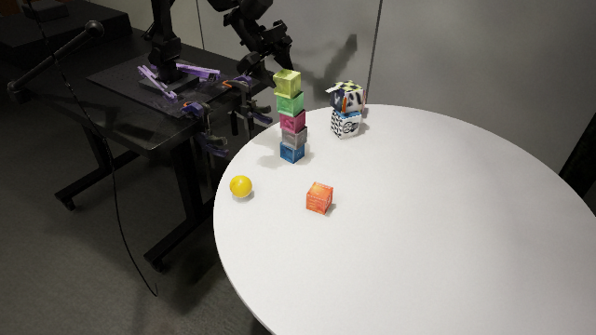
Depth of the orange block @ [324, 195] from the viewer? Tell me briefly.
The depth is 89.7 centimetres.
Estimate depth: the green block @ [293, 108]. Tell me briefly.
Approximately 95.4 centimetres.
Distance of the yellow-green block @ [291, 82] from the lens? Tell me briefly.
Its depth is about 92.3 centimetres.
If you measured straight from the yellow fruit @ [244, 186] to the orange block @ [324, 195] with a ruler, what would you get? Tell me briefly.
Approximately 20.6 centimetres.
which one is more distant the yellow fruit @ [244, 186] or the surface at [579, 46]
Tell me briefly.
The surface at [579, 46] is farther.
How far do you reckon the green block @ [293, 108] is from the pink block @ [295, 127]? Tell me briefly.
Looks like 6.2 centimetres.
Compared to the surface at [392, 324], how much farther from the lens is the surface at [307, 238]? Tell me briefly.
The surface at [307, 238] is farther by 15.9 centimetres.
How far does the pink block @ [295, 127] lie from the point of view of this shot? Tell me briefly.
It's roughly 99.4 centimetres from the lens.
